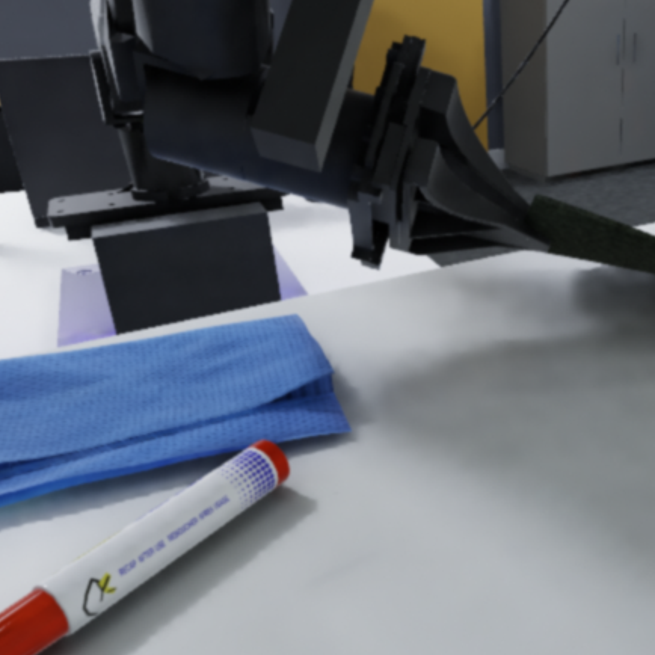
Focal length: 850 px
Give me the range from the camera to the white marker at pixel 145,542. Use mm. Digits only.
297
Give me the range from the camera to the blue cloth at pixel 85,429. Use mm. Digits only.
401
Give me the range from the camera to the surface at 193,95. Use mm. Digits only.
415
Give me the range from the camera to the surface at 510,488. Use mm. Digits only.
324
